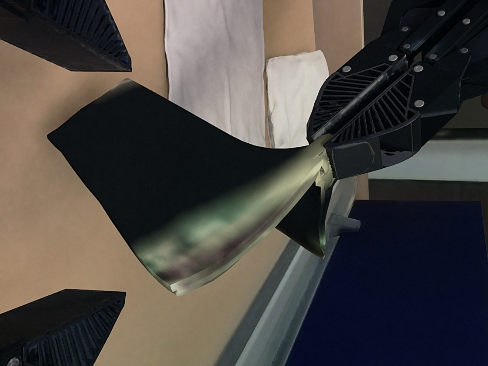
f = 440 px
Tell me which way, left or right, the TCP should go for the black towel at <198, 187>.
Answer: Right, judging by the image.
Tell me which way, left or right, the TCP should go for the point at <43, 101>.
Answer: Left, judging by the image.
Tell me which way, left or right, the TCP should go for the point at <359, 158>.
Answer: Right, judging by the image.
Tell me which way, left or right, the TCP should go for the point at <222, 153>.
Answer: Right, judging by the image.
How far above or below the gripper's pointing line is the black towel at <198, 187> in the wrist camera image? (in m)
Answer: About 0.004 meters up.
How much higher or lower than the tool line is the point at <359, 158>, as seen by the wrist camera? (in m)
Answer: You need 0.018 meters up.
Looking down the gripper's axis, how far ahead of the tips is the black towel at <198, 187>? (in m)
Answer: 0.029 meters.
